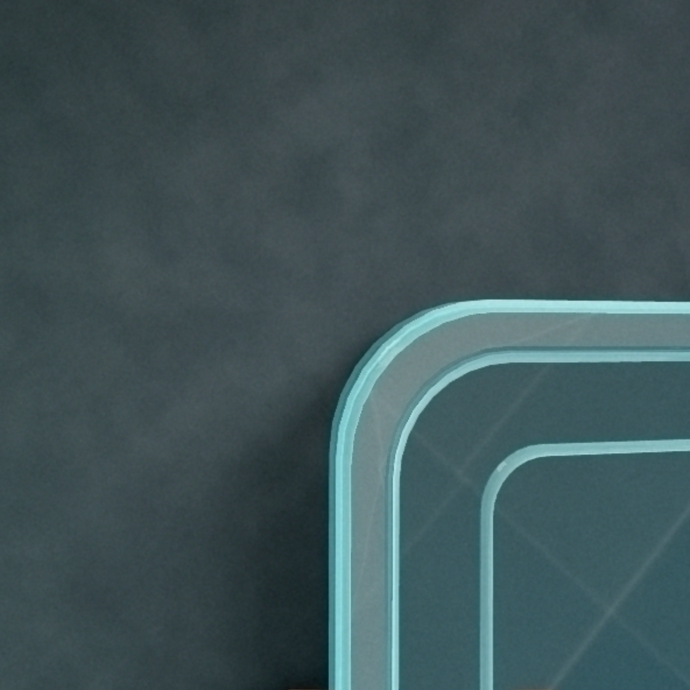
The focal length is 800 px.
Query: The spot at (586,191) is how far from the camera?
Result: Depth: 14.1 cm.
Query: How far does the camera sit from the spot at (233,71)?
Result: The depth is 13.1 cm.
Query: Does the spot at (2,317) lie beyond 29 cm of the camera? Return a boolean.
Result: False
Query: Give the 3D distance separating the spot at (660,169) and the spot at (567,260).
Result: The distance is about 2.6 cm.
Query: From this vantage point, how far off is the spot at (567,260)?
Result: Maybe 14.1 cm.
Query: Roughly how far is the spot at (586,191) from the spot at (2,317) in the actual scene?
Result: It comes to 10.0 cm.
